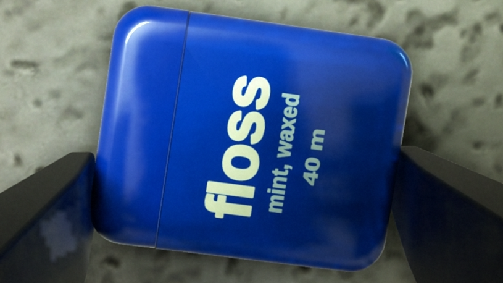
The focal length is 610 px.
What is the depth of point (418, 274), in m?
0.099
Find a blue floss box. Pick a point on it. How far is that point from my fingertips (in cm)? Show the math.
Where the fingertips would meet: pixel (233, 177), depth ≈ 11.2 cm
Blue floss box: pixel (204, 151), depth ≈ 10.2 cm
Ahead = object depth − fingertip depth = 10.2 − 11.2 = -1.0 cm
Right of the fingertips ≈ -0.5 cm
Down from the fingertips ≈ -0.6 cm
Distance = √(ahead² + right² + down²) = √((-1.0)² + (-0.5)² + (-0.6)²) = 1.3 cm
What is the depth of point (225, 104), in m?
0.102
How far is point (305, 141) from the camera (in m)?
0.103
